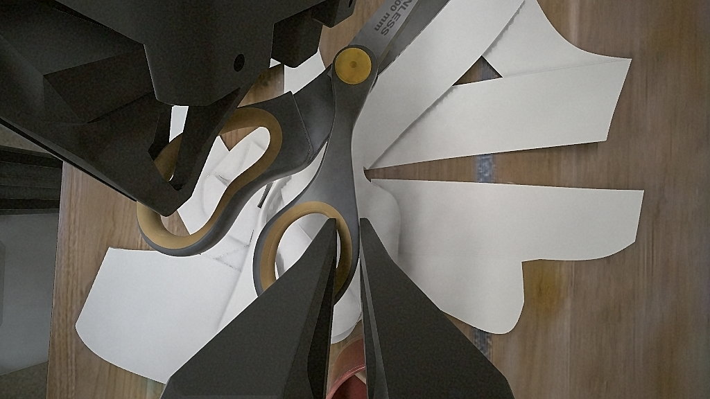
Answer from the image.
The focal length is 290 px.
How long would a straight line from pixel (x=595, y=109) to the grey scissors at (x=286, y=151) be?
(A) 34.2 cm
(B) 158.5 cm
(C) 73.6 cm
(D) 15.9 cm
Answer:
A
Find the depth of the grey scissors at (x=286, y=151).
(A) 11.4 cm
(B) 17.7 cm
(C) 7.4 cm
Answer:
A
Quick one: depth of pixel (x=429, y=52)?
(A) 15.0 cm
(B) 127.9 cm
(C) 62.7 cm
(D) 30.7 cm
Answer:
D
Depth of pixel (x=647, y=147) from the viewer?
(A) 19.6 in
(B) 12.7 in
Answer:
B
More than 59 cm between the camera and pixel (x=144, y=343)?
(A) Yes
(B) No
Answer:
B
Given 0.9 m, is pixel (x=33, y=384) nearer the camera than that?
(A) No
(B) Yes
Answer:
A
